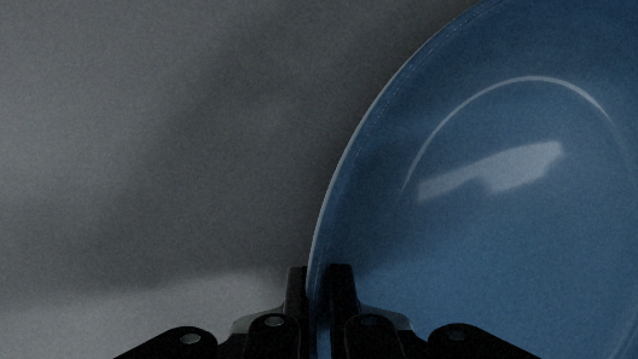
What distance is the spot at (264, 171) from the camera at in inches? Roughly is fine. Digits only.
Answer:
7
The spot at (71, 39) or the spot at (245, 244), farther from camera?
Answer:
spot at (245, 244)
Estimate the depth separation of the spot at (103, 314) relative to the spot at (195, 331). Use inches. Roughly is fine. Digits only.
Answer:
2
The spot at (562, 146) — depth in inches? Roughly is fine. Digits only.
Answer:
9
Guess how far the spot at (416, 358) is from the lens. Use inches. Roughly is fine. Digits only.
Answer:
5
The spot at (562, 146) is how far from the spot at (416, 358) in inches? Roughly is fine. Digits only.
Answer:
5
